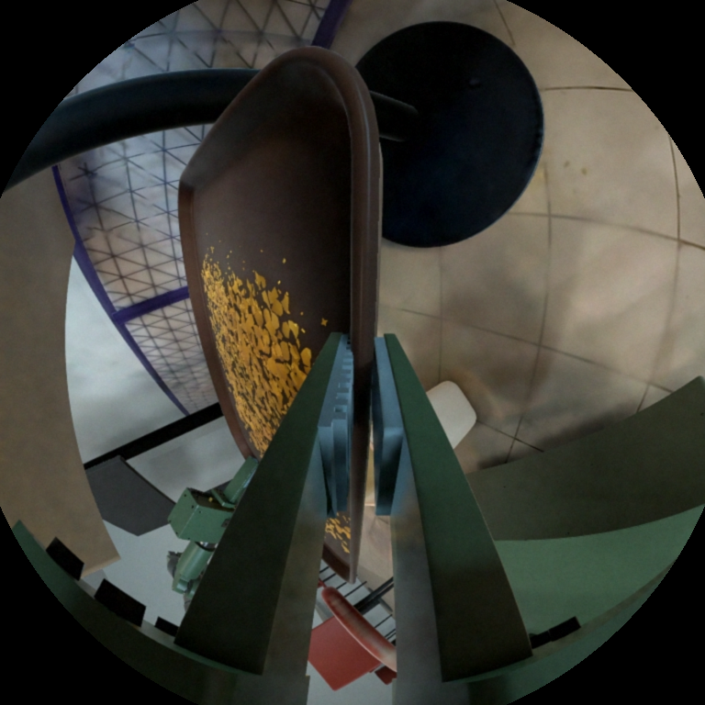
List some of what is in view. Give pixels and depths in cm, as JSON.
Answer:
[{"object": "red chair", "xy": [340, 646], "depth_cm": 81.6}]

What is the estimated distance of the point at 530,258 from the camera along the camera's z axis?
0.314 metres

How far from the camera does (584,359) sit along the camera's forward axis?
0.288m

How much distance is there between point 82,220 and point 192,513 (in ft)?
2.725

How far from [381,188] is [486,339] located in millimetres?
432

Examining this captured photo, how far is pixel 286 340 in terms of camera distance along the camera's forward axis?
0.426 feet

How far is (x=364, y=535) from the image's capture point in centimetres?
148.1

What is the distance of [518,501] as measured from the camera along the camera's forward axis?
269 mm

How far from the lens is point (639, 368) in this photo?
21.3 cm

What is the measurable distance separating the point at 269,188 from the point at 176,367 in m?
1.698

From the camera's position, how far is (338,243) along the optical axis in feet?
0.257

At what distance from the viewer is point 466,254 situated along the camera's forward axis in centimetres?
40.0

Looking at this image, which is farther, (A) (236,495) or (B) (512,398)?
(B) (512,398)

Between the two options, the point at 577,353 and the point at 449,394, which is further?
the point at 449,394

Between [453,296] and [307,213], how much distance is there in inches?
16.67

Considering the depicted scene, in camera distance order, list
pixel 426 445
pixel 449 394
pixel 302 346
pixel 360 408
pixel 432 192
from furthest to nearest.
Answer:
pixel 449 394 → pixel 432 192 → pixel 302 346 → pixel 360 408 → pixel 426 445

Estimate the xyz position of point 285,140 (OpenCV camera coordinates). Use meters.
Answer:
(-0.026, -0.083, 0.078)

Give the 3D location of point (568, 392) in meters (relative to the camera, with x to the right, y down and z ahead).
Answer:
(0.346, 0.064, 0.322)
